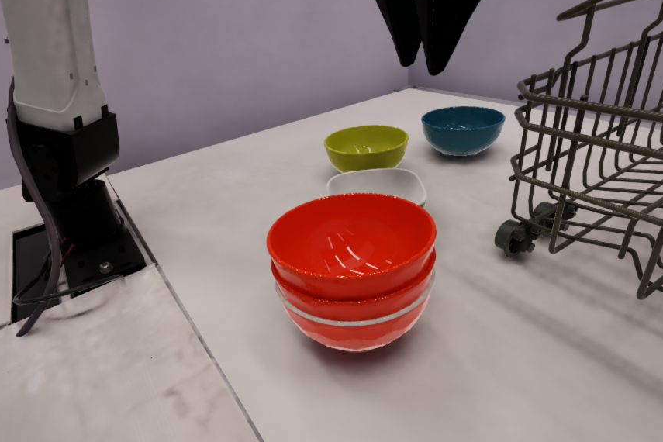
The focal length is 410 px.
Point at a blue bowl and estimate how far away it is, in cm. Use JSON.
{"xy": [461, 122], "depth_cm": 63.8}
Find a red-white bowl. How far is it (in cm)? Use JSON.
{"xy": [356, 341], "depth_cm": 25.7}
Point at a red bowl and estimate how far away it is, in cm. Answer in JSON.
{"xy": [357, 312], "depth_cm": 24.0}
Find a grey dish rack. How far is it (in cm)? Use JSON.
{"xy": [509, 239], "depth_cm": 36.3}
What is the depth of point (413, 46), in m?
0.345
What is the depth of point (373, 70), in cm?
96.7
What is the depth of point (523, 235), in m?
0.356
